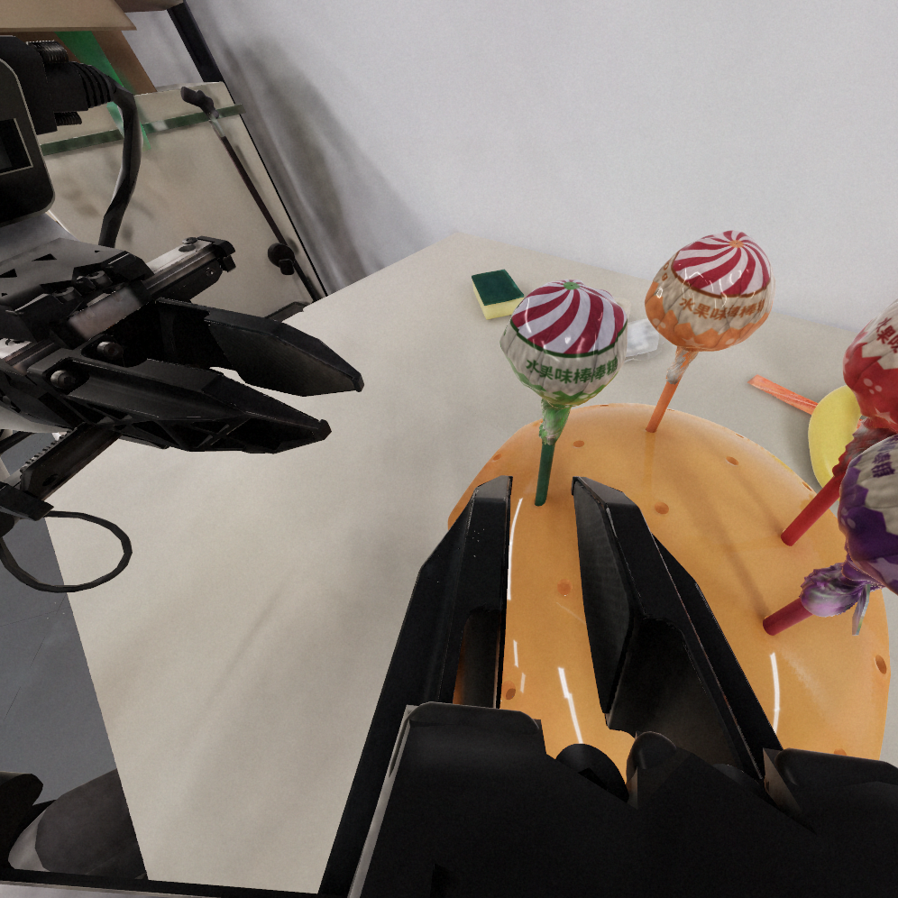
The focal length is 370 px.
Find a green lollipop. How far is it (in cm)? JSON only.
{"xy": [539, 343], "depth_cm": 7.2}
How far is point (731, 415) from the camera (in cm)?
42.8
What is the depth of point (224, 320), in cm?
12.1
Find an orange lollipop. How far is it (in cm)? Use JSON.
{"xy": [736, 292], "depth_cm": 7.9}
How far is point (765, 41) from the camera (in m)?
0.398
